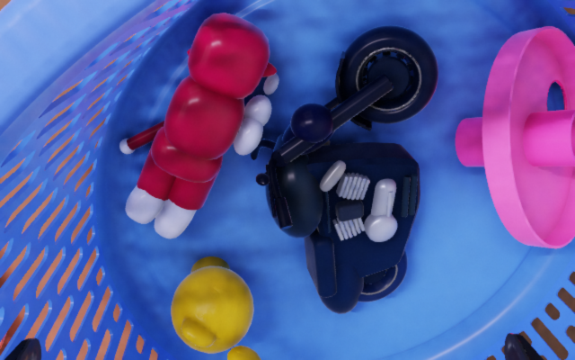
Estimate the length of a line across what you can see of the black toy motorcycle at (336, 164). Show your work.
True size ≈ 17.8 cm
Edge pixels: (317, 293), (356, 37)
Apparent size = sqrt((356 - 317)^2 + (293 - 37)^2) = 259 px
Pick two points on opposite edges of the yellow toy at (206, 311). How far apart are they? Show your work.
True size ≈ 5.5 cm
Edge pixels: (171, 316), (253, 305)
Apparent size = sqrt((253 - 171)^2 + (316 - 305)^2) = 83 px
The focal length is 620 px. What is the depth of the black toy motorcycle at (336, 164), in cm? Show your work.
Depth = focal length * true size / apparent size = 620 * 17.8 / 259 = 42.6 cm
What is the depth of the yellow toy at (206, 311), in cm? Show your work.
Depth = focal length * true size / apparent size = 620 * 5.5 / 83 = 41.1 cm
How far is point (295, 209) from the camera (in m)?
0.394
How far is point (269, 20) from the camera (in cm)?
38.9
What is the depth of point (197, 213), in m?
0.442
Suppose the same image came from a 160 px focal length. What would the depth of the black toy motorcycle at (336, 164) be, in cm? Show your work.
Depth = focal length * true size / apparent size = 160 * 17.8 / 259 = 11.0 cm
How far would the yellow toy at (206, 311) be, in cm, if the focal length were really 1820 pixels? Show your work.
Depth = focal length * true size / apparent size = 1820 * 5.5 / 83 = 120.6 cm
